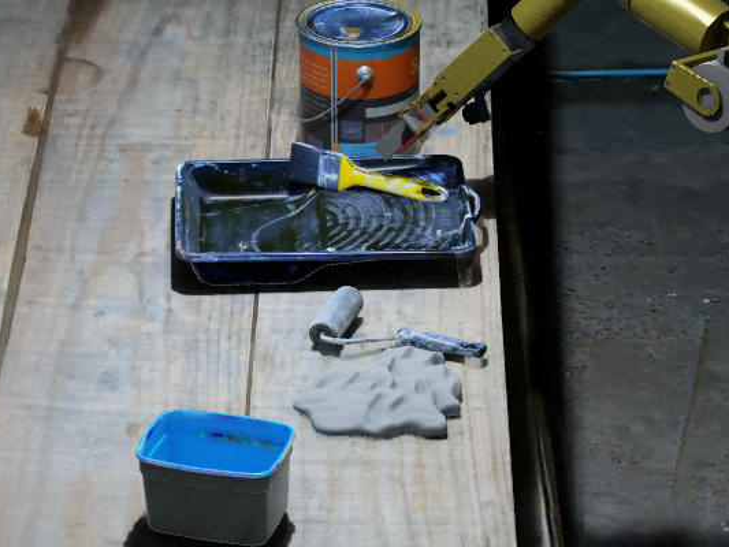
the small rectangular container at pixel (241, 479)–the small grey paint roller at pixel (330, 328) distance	1.4 feet.
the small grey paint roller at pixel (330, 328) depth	12.5 feet.
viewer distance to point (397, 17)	13.8 feet.
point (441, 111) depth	13.1 feet.
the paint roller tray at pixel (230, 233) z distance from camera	13.4 feet.
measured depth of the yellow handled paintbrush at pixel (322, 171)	13.5 feet.
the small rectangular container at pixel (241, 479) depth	11.2 feet.
